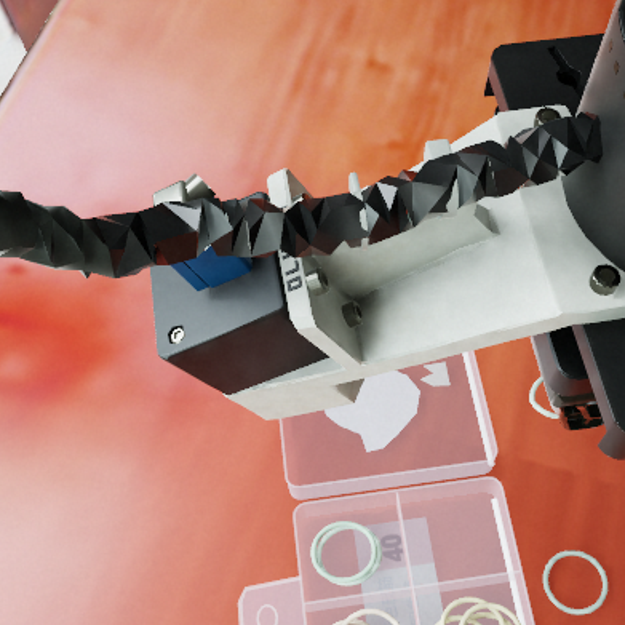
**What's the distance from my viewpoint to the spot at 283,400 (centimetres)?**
~19.4 cm

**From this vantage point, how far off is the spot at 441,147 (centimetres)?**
~15.4 cm

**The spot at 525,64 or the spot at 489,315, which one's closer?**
the spot at 489,315

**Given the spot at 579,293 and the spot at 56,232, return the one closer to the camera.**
the spot at 56,232

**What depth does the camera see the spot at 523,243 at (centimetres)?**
~16.8 cm

